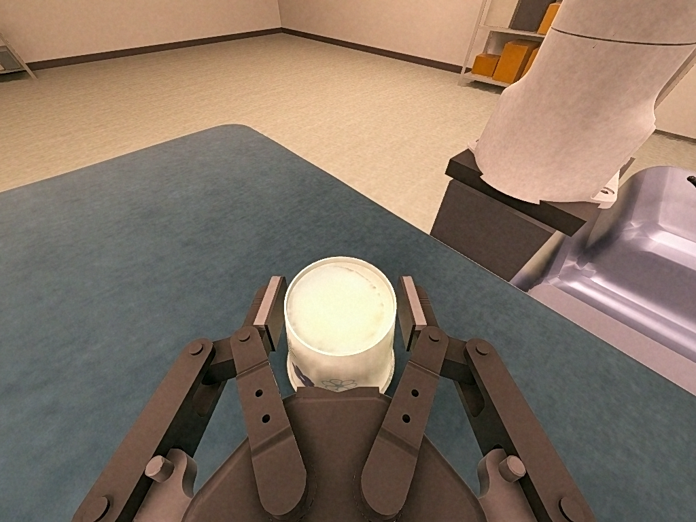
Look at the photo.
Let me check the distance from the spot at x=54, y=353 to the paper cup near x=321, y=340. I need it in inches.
9.1
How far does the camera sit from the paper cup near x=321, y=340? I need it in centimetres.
10.9
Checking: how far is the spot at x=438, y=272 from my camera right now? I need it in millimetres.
242
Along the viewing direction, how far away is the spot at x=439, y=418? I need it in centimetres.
16.5
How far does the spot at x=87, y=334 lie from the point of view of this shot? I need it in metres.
0.199
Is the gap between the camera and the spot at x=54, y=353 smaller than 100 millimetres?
Nope
